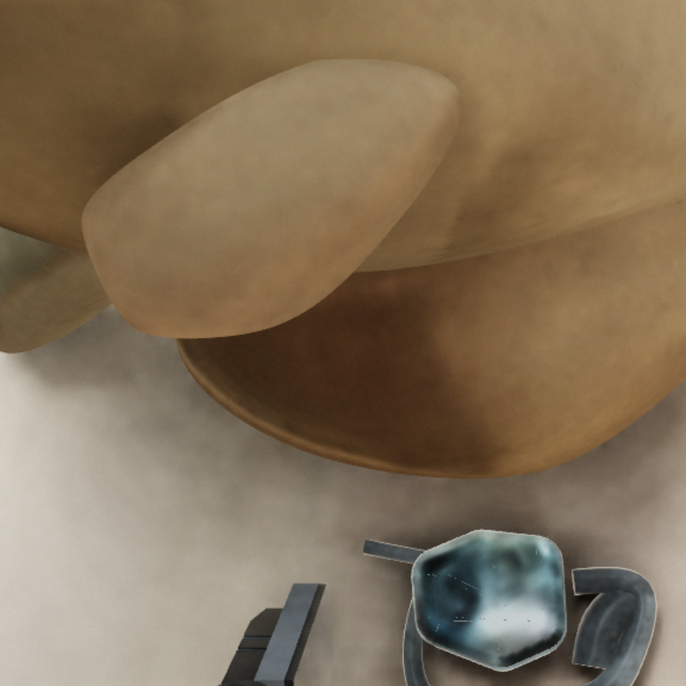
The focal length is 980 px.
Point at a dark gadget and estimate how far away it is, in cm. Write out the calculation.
Location: (501, 613)
Endpoints: (461, 536), (472, 660)
Size in the image = √((472 - 461)² + (660 - 536)²) = 124 px
Real size ≈ 2.7 cm
Depth = focal length · real size / size in the image = 980 · 2.7 / 124 = 21.3 cm
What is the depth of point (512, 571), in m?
0.214
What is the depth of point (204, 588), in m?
0.237
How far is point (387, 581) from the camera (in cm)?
23.6
